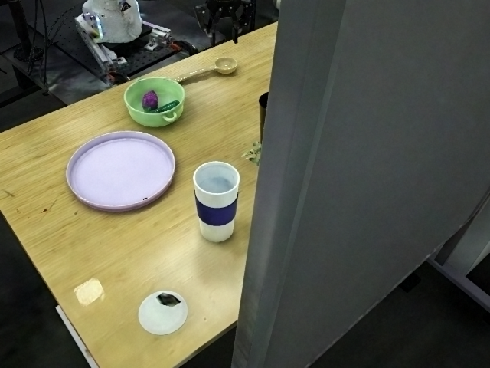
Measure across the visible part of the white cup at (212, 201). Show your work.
Actual size: about 8.0 cm
Opposite edges: (196, 201), (237, 201)
Size in the image = 237 - 196 = 41 px
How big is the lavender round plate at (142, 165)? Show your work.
Actual size: about 24.8 cm
Opposite edges: (65, 171), (174, 171)
Size in the image = 174 - 65 = 109 px
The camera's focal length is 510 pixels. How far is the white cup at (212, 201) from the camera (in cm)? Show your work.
Depth = focal length * actual size / size in the image = 510 * 8.0 / 41 = 99.5 cm
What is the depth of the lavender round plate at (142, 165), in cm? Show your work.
Depth = focal length * actual size / size in the image = 510 * 24.8 / 109 = 116.0 cm
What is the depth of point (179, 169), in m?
1.200
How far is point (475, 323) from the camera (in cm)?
186.9
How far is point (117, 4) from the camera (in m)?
1.491
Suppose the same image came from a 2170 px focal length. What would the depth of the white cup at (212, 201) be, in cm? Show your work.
Depth = focal length * actual size / size in the image = 2170 * 8.0 / 41 = 423.4 cm
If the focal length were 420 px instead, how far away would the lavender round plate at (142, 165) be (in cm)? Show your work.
Depth = focal length * actual size / size in the image = 420 * 24.8 / 109 = 95.6 cm
